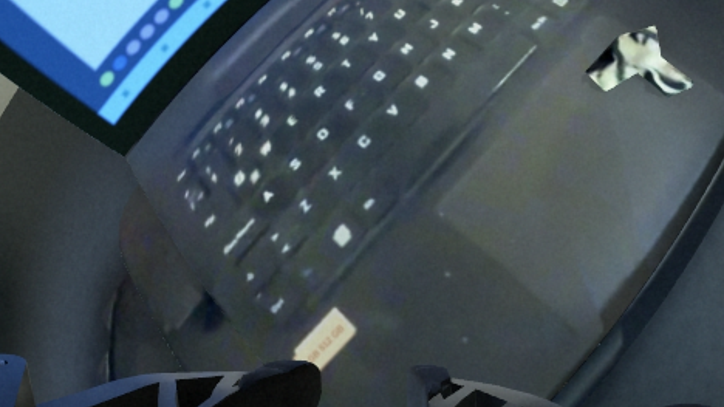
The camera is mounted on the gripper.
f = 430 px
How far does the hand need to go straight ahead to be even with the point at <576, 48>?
about 8 cm
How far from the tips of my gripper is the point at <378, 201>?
about 10 cm
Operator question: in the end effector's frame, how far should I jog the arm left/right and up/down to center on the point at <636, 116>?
10 cm right, 8 cm up
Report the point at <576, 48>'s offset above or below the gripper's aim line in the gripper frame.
12 cm up
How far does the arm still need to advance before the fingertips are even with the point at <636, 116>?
about 7 cm
